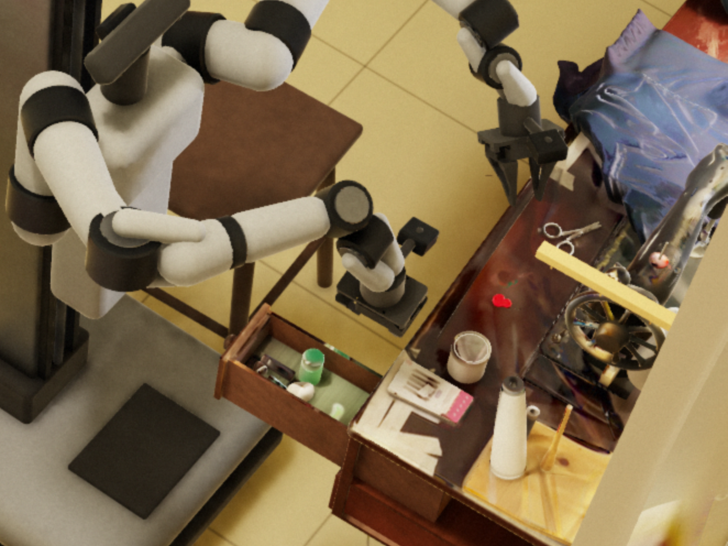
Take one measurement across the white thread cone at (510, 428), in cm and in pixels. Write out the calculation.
True size ~ 4.1 cm
Endpoints: (494, 428), (526, 428)
Size in pixels = 526 - 494 = 32 px
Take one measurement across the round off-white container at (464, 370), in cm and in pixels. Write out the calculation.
True size ~ 4.8 cm
Endpoints: (447, 365), (482, 375)
Size in pixels = sqrt((482 - 447)**2 + (375 - 365)**2) = 36 px
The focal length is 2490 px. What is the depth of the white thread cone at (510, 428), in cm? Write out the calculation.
Depth = focal length * true size / size in pixels = 2490 * 4.1 / 32 = 319.0 cm
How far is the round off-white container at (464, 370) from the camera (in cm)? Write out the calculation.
Depth = focal length * true size / size in pixels = 2490 * 4.8 / 36 = 332.0 cm
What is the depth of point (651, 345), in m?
3.172
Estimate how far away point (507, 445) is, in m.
3.178
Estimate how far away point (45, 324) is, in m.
3.670
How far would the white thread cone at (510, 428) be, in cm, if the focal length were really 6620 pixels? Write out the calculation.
Depth = focal length * true size / size in pixels = 6620 * 4.1 / 32 = 848.2 cm
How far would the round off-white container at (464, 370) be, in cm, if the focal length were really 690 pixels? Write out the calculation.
Depth = focal length * true size / size in pixels = 690 * 4.8 / 36 = 92.0 cm
